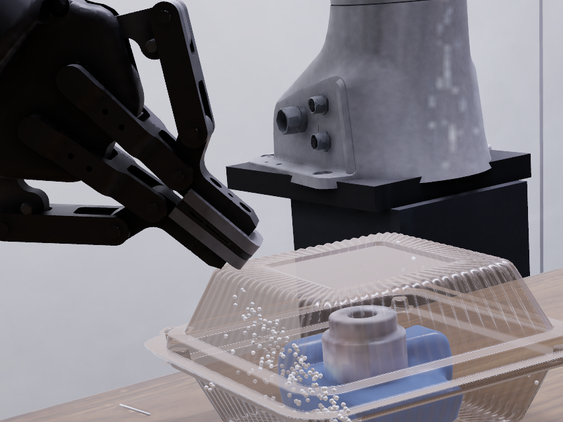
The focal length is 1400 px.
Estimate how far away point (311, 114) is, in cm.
116.3
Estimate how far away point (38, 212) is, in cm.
58.8
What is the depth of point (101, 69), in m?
0.566
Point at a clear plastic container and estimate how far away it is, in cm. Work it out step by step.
Position in the image: (430, 366)
Edges: (200, 387), (547, 316)
Span in pixels = √((547 − 200)² + (387 − 316)²) = 354 px
Actual span ≈ 14.3 cm
Distance = focal length × actual span ÷ span in pixels = 1400 × 14.3 ÷ 354 = 56.6 cm
